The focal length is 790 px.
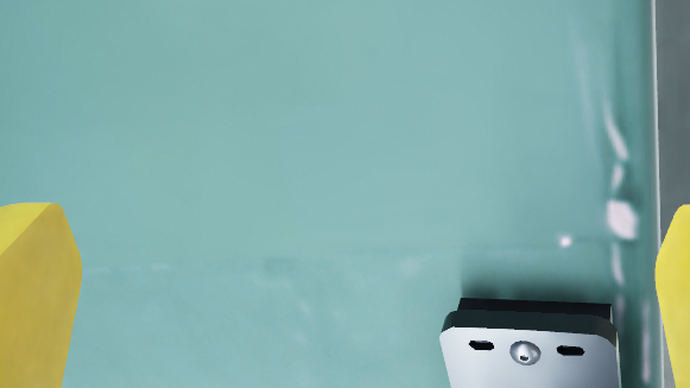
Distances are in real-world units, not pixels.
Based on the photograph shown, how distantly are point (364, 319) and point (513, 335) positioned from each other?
0.282 feet

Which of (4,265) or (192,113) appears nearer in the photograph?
(4,265)

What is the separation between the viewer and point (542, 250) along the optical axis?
12.42 inches

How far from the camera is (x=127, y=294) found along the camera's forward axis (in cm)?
41.9

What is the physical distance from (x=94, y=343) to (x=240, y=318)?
11.0 centimetres

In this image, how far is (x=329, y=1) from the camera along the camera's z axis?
27.8 cm

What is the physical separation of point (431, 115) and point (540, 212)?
0.190 feet

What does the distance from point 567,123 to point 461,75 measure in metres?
0.041

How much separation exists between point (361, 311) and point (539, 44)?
0.161 m

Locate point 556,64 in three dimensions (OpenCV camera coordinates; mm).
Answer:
(72, -44, 265)

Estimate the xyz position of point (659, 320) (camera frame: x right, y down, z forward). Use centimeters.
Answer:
(13.3, 5.4, 33.3)

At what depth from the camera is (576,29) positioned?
0.839 ft

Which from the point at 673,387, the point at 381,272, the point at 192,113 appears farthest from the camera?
the point at 673,387

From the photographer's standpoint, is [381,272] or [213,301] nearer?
[381,272]

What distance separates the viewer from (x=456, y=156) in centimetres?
30.1

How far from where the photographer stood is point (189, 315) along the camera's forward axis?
413 millimetres

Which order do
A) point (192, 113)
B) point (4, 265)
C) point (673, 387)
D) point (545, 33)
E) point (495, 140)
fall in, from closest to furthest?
point (4, 265) < point (545, 33) < point (495, 140) < point (192, 113) < point (673, 387)

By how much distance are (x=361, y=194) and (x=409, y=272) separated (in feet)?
0.146

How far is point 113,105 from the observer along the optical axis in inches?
13.38

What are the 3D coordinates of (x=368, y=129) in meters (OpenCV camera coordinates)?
(0.009, -0.025, 0.306)

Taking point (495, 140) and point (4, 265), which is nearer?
point (4, 265)

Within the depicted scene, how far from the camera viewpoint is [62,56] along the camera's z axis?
0.332 metres

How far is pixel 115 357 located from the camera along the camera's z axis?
0.460 m
